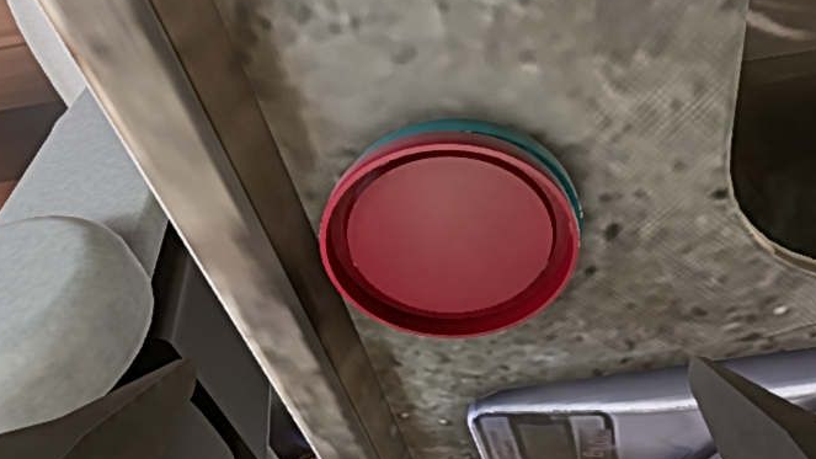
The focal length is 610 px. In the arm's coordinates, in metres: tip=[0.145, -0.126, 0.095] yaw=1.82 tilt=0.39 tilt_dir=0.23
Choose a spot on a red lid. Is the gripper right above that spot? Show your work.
Red lid: at (414, 266)
Going straight down, the gripper lands at: (449, 168)
Gap right in the picture ≈ -0.012 m
Gap up in the picture ≈ -0.039 m
Picture right, in the arm's axes = (cos(yaw), sin(yaw)) = (cos(1.82), sin(1.82)) = (-0.247, 0.969)
Picture up, in the arm's axes = (-sin(yaw), cos(yaw)) = (-0.969, -0.247)
Move = gap right · picture right + gap up · picture up = -0.012 · (-0.247, 0.969) + (-0.039) · (-0.969, -0.247) = (0.041, -0.002) m
Goal = tip + move = (0.145, -0.126) + (0.041, -0.002) = (0.186, -0.128) m
Length of the move = √(0.041² + (-0.002)²) = 0.041 m
Lined up (within 0.02 m)? 0.041 ≥ 0.02, so no
